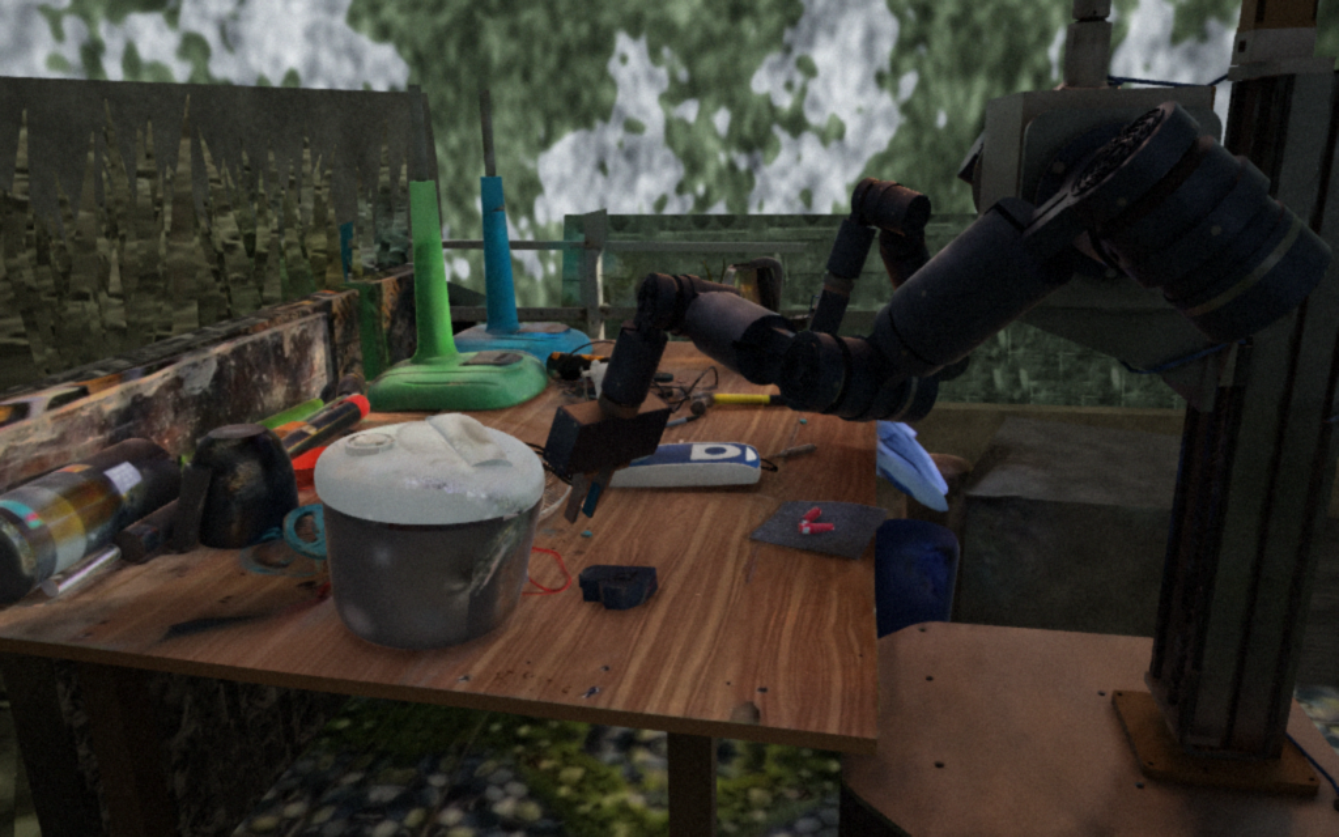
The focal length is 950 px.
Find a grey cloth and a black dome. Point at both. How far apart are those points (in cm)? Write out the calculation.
Grey cloth: pixel (842, 543), depth ≈ 119.3 cm
Black dome: pixel (217, 485), depth ≈ 121.4 cm
Gap across the image ≈ 79.5 cm
Depth gap = 121.4 − 119.3 = 2.1 cm
Total distance = √(gap across the image² + depth gap²) = √(79.5² + 2.1²) = 79.5 cm
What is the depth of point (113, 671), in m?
1.186
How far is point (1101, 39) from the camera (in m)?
0.976
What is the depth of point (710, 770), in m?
1.076
